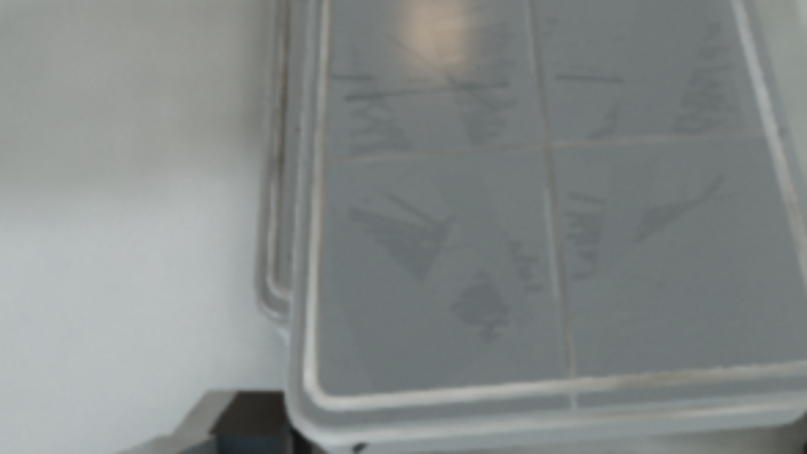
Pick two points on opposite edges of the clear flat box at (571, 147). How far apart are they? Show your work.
Actual size ≈ 7.5 cm
Opposite edges: (300, 147), (796, 147)
Size in pixels = 796 - 300 = 496 px
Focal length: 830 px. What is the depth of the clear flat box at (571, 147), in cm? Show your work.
Distance from the camera = focal length × actual size / size in pixels = 830 × 7.5 / 496 = 12.6 cm
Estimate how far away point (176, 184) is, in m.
0.171
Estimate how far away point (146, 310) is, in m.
0.157
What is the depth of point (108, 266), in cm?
16.2
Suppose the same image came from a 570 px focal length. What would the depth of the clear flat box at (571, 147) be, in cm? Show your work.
Distance from the camera = focal length × actual size / size in pixels = 570 × 7.5 / 496 = 8.6 cm
